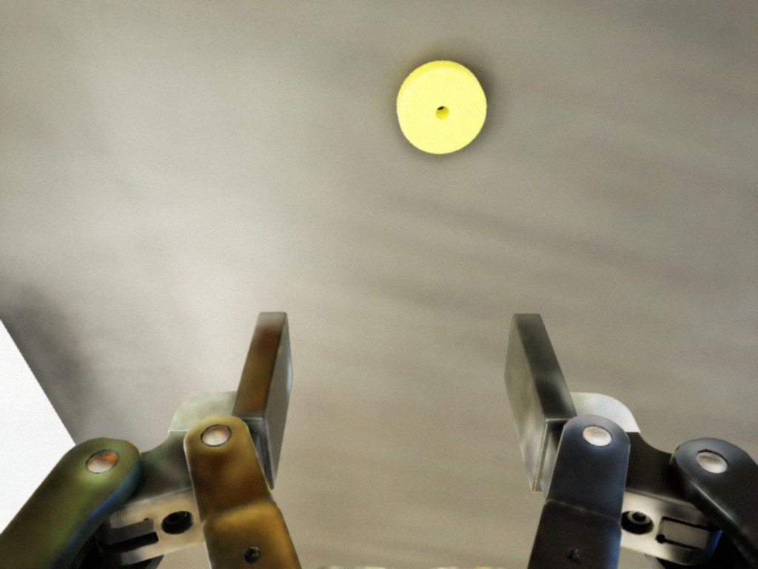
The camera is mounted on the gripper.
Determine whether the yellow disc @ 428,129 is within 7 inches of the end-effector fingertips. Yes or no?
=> yes
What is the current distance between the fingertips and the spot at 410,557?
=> Looks like 12.3 inches.
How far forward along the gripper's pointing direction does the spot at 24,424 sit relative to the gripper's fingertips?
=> Roughly 3.3 inches.
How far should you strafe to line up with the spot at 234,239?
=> Roughly 2.7 inches left for the spot at 234,239.
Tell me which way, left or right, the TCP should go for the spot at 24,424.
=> Left, no doubt.
